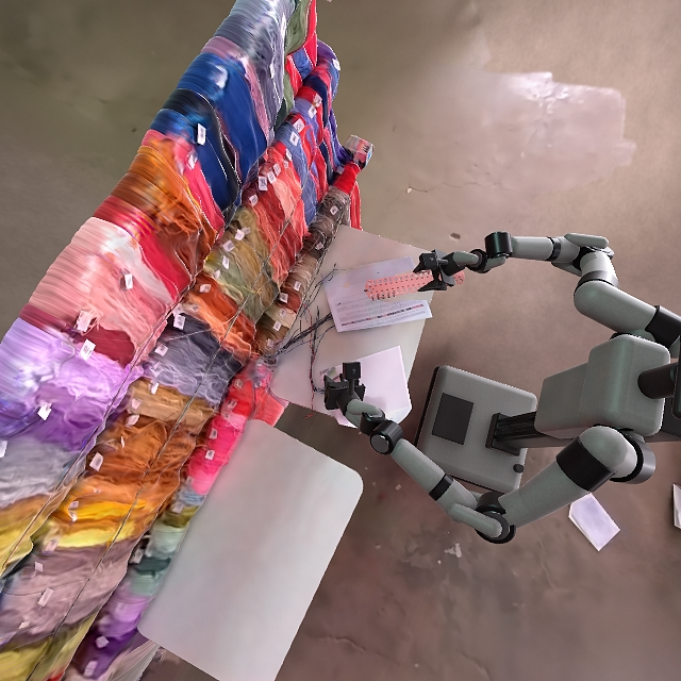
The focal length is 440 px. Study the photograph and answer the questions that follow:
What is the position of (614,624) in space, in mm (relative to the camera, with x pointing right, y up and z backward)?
(1219, -1262, -1938)

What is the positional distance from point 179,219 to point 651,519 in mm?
2439

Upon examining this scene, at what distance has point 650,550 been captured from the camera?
202.0cm

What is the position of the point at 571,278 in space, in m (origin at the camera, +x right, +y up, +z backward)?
(1.258, 0.338, -2.368)

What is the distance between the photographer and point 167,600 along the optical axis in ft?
3.62

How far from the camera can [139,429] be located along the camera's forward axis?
2.833 feet

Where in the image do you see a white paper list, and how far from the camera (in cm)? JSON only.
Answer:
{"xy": [359, 308], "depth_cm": 132.3}

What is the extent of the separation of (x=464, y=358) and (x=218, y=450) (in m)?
1.46

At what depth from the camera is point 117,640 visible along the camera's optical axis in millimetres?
1035

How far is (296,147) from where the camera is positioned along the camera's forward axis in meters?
1.01

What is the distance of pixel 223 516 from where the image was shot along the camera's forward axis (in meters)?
1.16

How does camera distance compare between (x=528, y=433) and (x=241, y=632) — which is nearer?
(x=241, y=632)

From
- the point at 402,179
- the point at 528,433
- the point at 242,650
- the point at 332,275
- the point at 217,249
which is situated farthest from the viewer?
the point at 402,179

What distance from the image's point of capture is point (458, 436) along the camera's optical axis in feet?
6.37

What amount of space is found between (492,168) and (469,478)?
1752 mm

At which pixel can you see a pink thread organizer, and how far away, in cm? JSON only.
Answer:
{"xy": [397, 286], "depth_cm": 128.2}

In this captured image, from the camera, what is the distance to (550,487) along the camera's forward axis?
835 millimetres

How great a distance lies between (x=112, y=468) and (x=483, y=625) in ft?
6.04

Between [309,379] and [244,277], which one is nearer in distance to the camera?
[244,277]
